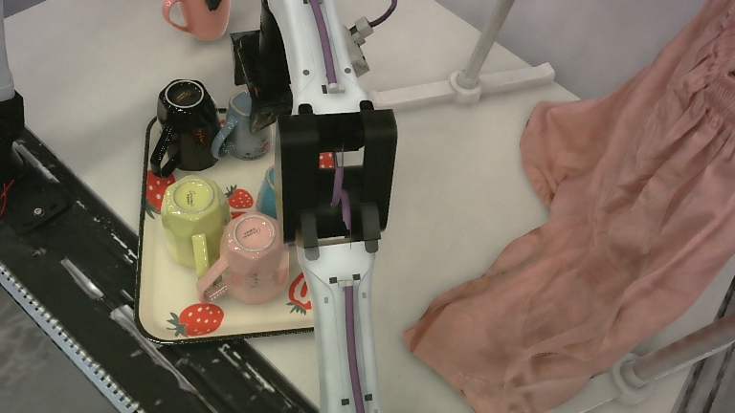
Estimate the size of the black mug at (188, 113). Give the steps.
Actual size ≈ 12.9 cm
Edges: (183, 171), (191, 80)
Size in pixels = √((191 - 183)² + (171 - 80)²) = 91 px
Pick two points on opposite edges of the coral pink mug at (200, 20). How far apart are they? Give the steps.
Actual size ≈ 10.2 cm
Edges: (164, 20), (228, 20)
Size in pixels = 228 - 164 = 64 px
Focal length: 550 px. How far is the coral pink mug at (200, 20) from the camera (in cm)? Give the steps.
Depth = focal length × actual size / size in pixels = 550 × 10.2 / 64 = 87.7 cm
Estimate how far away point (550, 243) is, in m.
0.717
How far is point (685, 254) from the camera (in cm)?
40.3
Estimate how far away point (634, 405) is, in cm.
69.7
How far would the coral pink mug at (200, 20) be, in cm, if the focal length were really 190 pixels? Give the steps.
Depth = focal length × actual size / size in pixels = 190 × 10.2 / 64 = 30.3 cm
